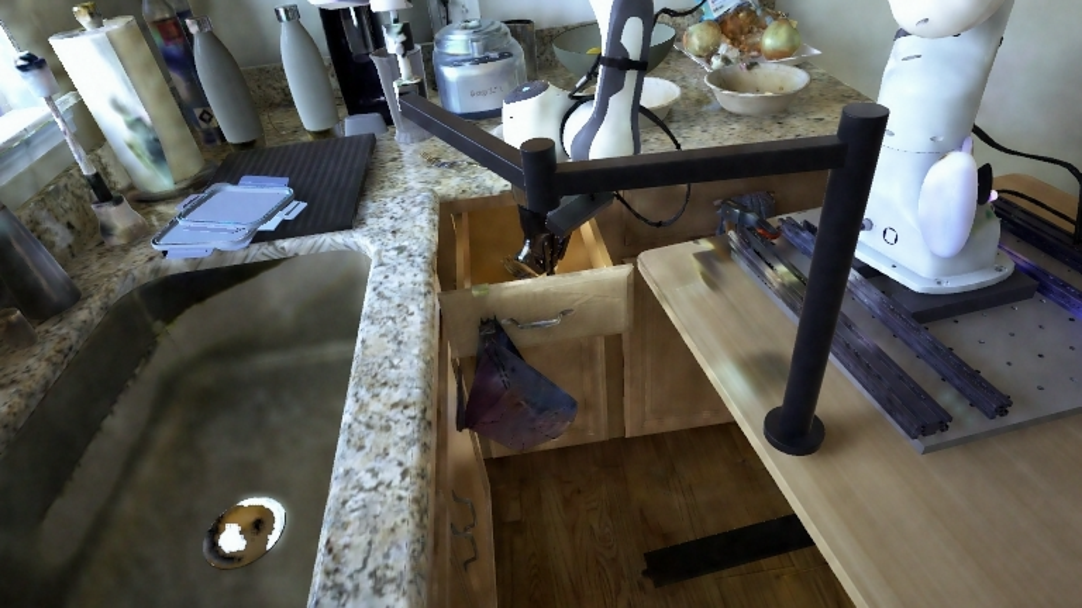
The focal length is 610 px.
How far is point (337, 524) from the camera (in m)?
0.572
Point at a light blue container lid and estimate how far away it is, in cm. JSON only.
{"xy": [272, 194], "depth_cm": 110.2}
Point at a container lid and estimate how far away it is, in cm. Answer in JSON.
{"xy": [192, 248], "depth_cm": 99.6}
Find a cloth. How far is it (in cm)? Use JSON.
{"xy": [498, 401], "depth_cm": 104.5}
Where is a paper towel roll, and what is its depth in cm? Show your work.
Pixel: (123, 64)
Edge pixels: (96, 120), (167, 85)
Span in the image = sqrt((167 - 96)**2 + (120 - 85)**2) = 79 px
Real span ~ 14.0 cm
Distance = focal length * real span / span in the image = 610 * 14.0 / 79 = 108.1 cm
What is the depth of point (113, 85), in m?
1.071
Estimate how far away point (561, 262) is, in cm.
118.7
